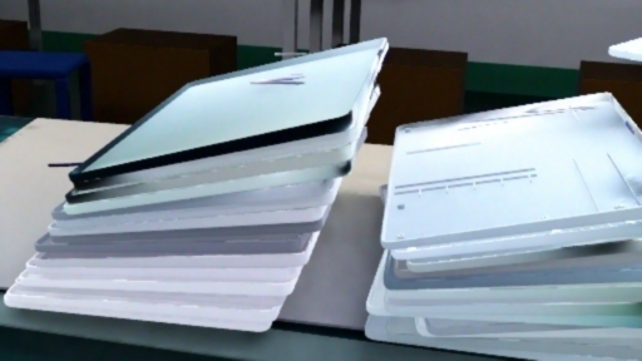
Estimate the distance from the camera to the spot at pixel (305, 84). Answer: 72.2 centimeters
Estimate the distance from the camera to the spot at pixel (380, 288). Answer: 62.0 centimeters
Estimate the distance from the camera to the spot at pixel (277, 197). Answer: 57.3 centimeters
